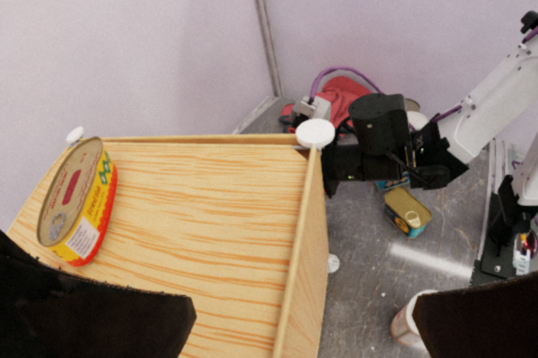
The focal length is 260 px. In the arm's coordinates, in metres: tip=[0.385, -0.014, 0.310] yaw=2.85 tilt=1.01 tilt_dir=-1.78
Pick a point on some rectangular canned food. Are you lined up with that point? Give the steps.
Rectangular canned food: pixel (399, 198)
Going straight down, the gripper lands at: (330, 352)
Gap right in the image ≈ 0.151 m
Gap up in the image ≈ 0.268 m
Image right, in the arm's axes = (cos(yaw), sin(yaw)) = (cos(2.85), sin(2.85)) = (-0.958, 0.287)
Image up, in the arm's axes = (-sin(yaw), cos(yaw)) = (-0.287, -0.958)
Move = gap right × image right + gap up × image up = 0.151 × (-0.958, 0.287) + 0.268 × (-0.287, -0.958) = (-0.222, -0.213) m
Goal = tip + move = (0.385, -0.014) + (-0.222, -0.213) = (0.163, -0.227) m
Distance to move = √((-0.222)² + (-0.213)²) = 0.308 m
Lined up (within 0.02 m)? 0.308 ≥ 0.02, so no
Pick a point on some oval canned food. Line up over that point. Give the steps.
Oval canned food: pixel (94, 186)
Going straight down, the gripper lands at: (330, 352)
Gap right in the image ≈ -0.199 m
Gap up in the image ≈ 0.092 m
Image right, in the arm's axes = (cos(yaw), sin(yaw)) = (cos(2.85), sin(2.85)) = (-0.958, 0.287)
Image up, in the arm's axes = (-sin(yaw), cos(yaw)) = (-0.287, -0.958)
Move = gap right × image right + gap up × image up = -0.199 × (-0.958, 0.287) + 0.092 × (-0.287, -0.958) = (0.164, -0.145) m
Goal = tip + move = (0.385, -0.014) + (0.164, -0.145) = (0.549, -0.159) m
Distance to move = √(0.164² + (-0.145)²) = 0.219 m
Lined up before the move (within 0.02 m)? 0.219 ≥ 0.02, so no
